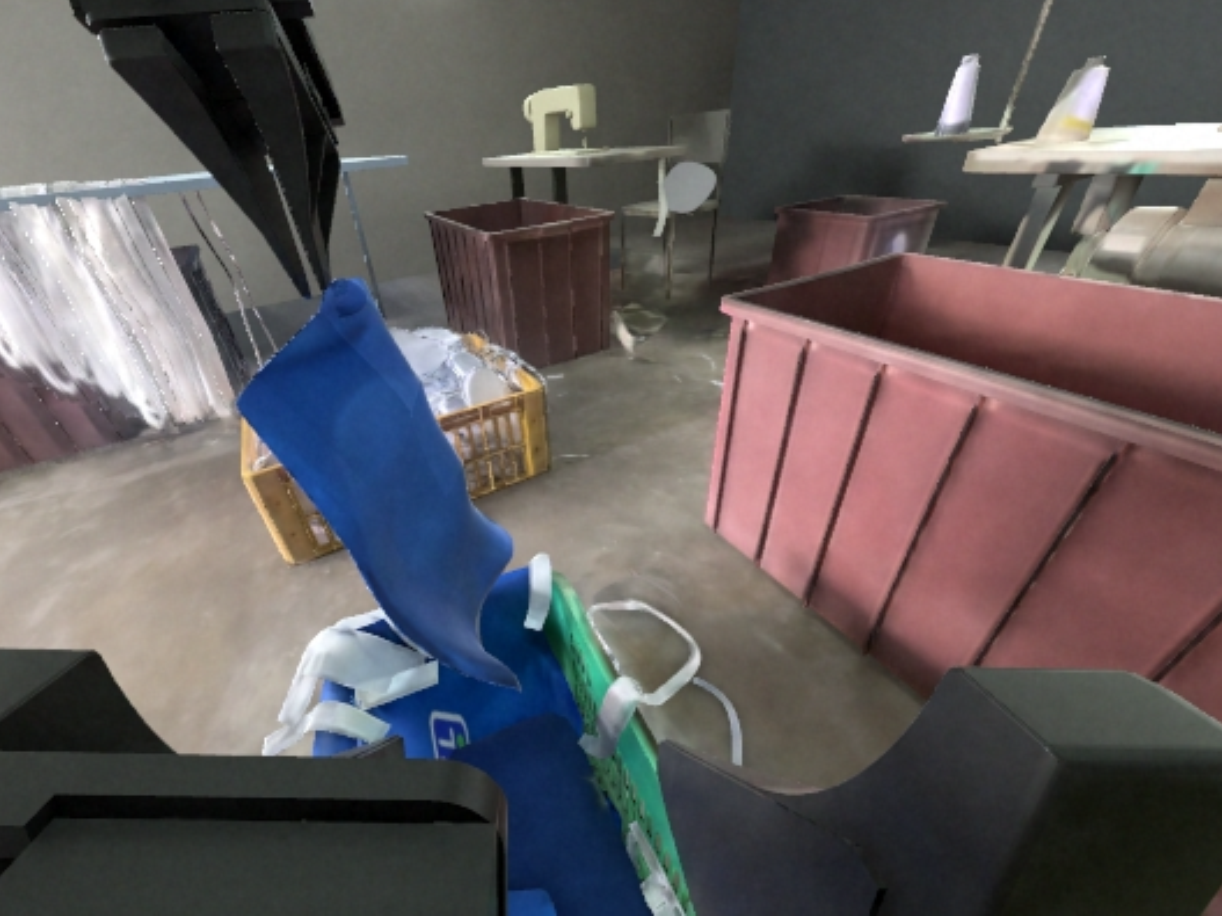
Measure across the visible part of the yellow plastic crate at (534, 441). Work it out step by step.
Actual size ≈ 25.5 cm
Edges: (456, 442), (547, 403)
Size in the image = √((547 − 456)² + (442 − 403)²) = 99 px
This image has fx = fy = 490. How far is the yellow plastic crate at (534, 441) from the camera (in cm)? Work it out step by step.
Depth = focal length × actual size / size in the image = 490 × 25.5 / 99 = 126.2 cm
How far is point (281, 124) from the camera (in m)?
0.209
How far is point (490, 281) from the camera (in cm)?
179.4
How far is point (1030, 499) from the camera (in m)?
0.572
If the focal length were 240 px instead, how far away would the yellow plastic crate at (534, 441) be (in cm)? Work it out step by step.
Depth = focal length × actual size / size in the image = 240 × 25.5 / 99 = 61.8 cm
